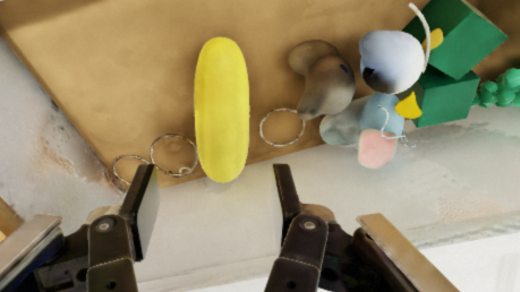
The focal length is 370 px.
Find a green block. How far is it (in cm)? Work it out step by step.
Position in the image: (462, 24)
Edge pixels: (423, 7), (480, 61)
Size in the image = sqrt((480 - 423)^2 + (61 - 7)^2) = 79 px
Real size ≈ 4.0 cm
Distance from the camera = focal length * real size / size in the image = 370 * 4.0 / 79 = 18.7 cm
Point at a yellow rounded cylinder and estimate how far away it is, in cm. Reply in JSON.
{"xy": [213, 77], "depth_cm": 18.6}
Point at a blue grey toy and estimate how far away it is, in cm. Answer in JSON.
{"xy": [367, 112], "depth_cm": 20.0}
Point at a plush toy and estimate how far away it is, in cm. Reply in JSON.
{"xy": [384, 60], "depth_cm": 16.8}
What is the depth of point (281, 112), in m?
0.24
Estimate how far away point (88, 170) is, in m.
0.24
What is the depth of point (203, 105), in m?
0.20
